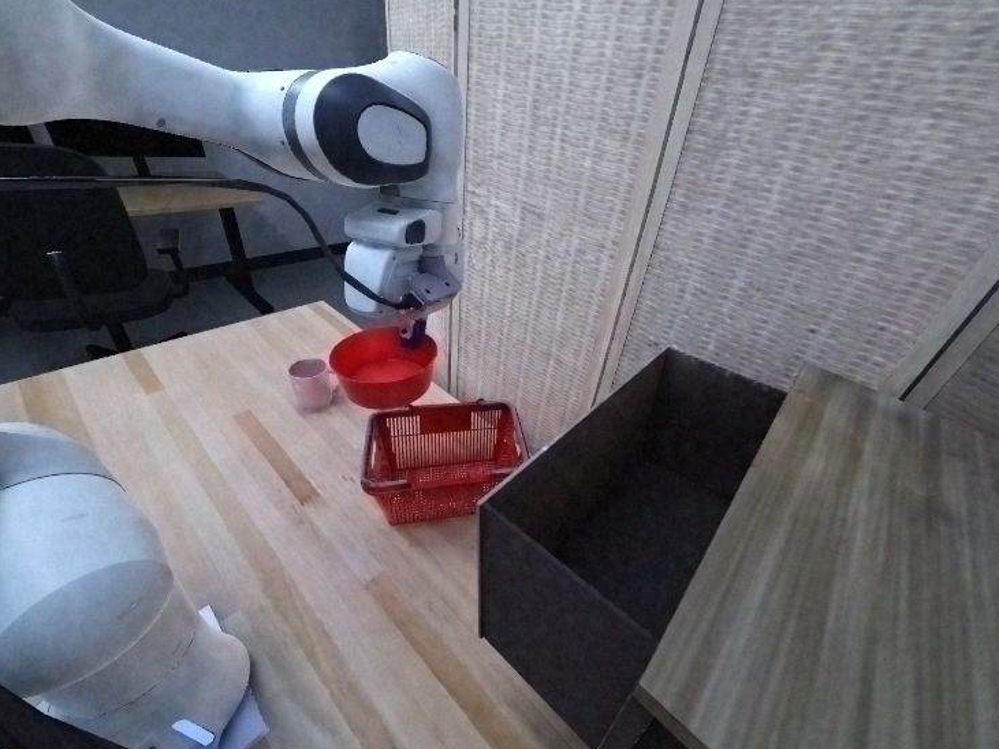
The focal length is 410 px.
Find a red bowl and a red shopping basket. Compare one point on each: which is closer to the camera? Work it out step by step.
Red bowl: pixel (369, 373), depth: about 51.1 cm
Red shopping basket: pixel (446, 413), depth: about 82.8 cm
Compare the depths: 51.1 < 82.8
Closer to the camera: red bowl
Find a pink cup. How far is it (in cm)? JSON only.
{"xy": [312, 387], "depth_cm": 91.9}
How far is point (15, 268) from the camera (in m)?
1.45
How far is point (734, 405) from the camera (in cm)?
51.4
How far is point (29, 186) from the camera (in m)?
0.18
